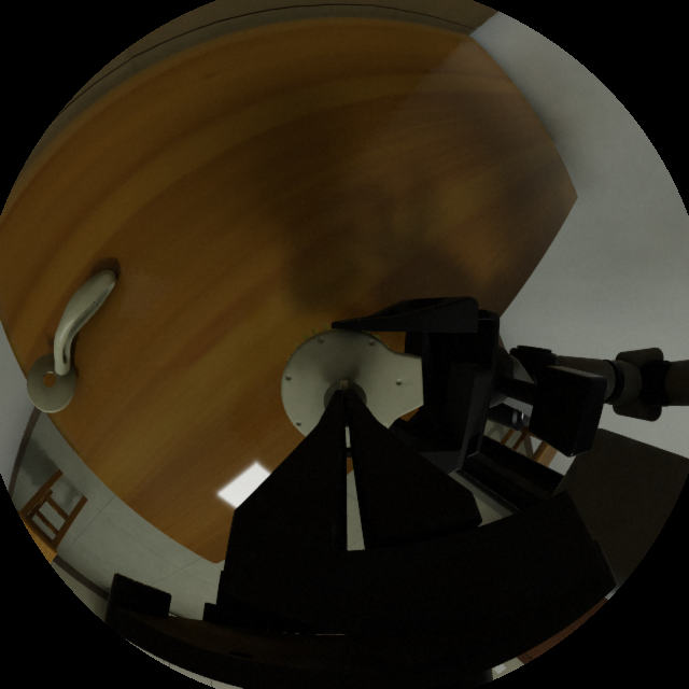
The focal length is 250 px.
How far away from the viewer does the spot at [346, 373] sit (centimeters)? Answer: The camera is 12.7 cm from the spot at [346, 373].
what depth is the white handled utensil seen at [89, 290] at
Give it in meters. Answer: The camera is 0.134 m from the white handled utensil seen at [89, 290].
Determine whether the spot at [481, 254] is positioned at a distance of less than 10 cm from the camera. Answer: nope
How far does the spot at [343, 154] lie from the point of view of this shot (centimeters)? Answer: Maybe 22.1 cm.
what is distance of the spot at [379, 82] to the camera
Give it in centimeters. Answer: The spot at [379, 82] sits about 21.8 cm away.
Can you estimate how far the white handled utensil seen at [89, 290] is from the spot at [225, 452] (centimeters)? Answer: Looks like 20.2 cm.
